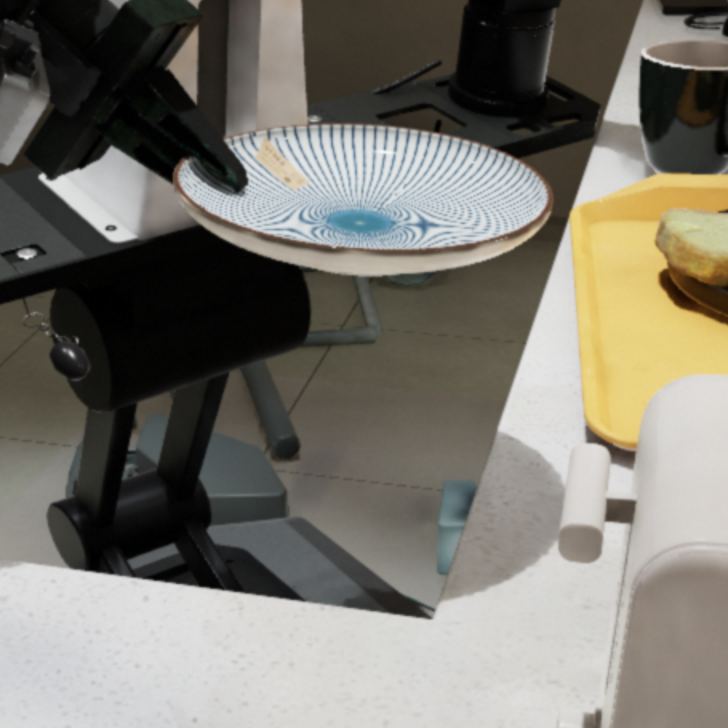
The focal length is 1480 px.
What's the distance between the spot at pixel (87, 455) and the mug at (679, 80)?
64.6 centimetres

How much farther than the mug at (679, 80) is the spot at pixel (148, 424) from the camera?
125.5 centimetres

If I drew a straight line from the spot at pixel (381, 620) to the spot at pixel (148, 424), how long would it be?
178.0 centimetres

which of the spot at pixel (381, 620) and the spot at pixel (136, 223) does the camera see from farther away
the spot at pixel (136, 223)

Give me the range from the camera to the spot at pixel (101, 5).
72.2 centimetres

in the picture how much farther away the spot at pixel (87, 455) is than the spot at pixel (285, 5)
35.6 centimetres

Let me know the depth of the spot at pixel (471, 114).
130.6 centimetres

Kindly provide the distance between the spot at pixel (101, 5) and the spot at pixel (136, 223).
35.8 centimetres

